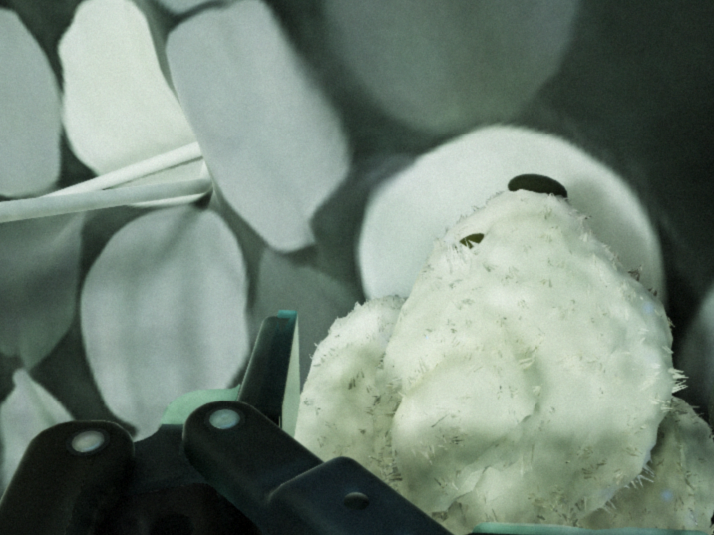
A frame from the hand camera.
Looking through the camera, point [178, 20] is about 10.0 inches away.
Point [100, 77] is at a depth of 13.0 inches.
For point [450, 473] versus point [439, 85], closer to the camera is point [450, 473].
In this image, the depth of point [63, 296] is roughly 13.4 inches.
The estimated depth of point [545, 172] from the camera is 8.1 inches.
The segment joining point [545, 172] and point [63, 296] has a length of 9.0 inches.
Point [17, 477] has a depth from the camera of 3.9 inches.
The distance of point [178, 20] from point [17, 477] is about 7.5 inches.
